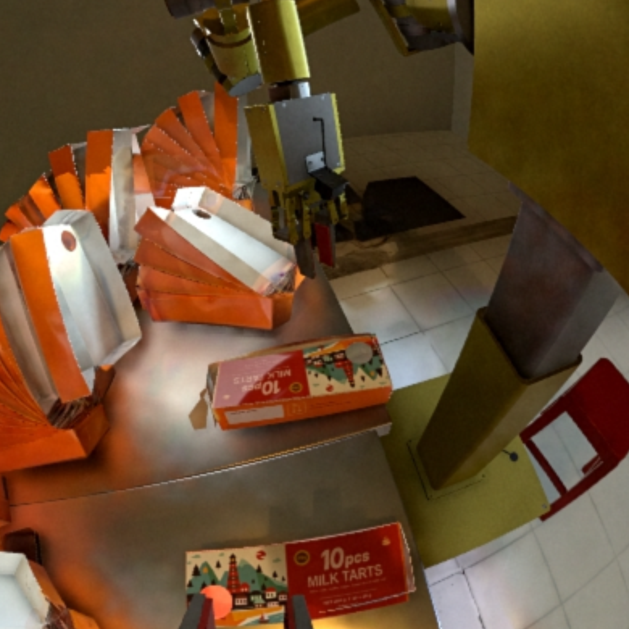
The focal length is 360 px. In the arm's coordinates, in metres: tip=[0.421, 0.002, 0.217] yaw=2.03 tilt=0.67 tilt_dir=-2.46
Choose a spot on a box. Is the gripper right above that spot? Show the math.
Box: pixel (328, 576)
Spot straight below the gripper: (300, 598)
Error right in the picture ≈ 0.031 m
Error up in the picture ≈ 0.022 m
Picture right, in the arm's axes = (cos(yaw), sin(yaw)) = (cos(2.03), sin(2.03)) = (-0.443, 0.896)
Picture up, in the arm's axes = (-sin(yaw), cos(yaw)) = (-0.896, -0.443)
Move = error right · picture right + error up · picture up = 0.031 · (-0.443, 0.896) + 0.022 · (-0.896, -0.443) = (-0.033, 0.018) m
Target = tip + move = (0.421, 0.002) + (-0.033, 0.018) = (0.388, 0.020) m
Distance to move = √((-0.033)² + 0.018²) = 0.038 m
Lined up (within 0.02 m)? 0.038 ≥ 0.02, so no
